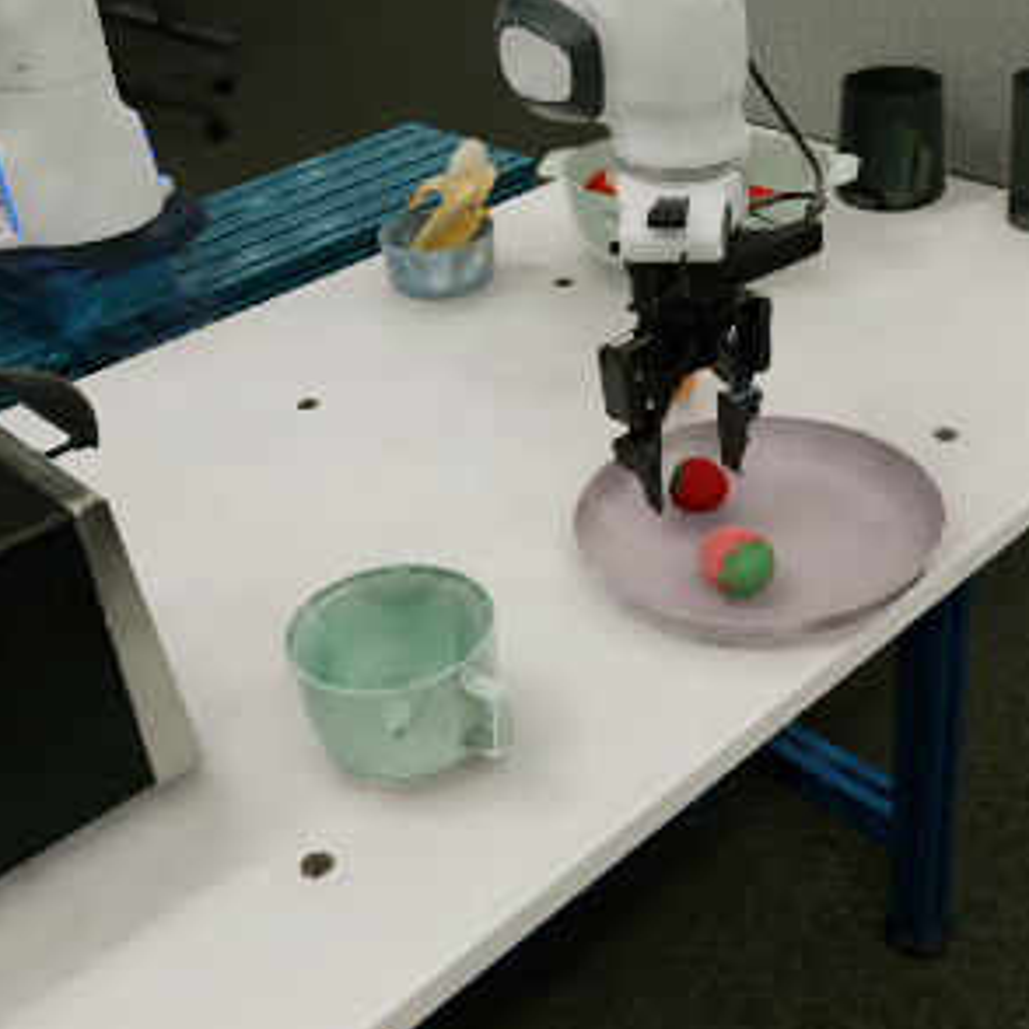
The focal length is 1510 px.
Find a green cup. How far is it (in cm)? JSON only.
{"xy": [383, 708], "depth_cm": 85.5}
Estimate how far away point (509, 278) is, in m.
1.502
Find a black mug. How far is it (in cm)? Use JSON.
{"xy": [904, 169], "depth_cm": 155.6}
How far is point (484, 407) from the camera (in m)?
1.284
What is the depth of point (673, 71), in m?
0.906
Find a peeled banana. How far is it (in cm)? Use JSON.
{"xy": [463, 204], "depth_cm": 142.5}
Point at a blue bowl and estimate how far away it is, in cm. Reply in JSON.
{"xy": [428, 285], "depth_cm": 144.9}
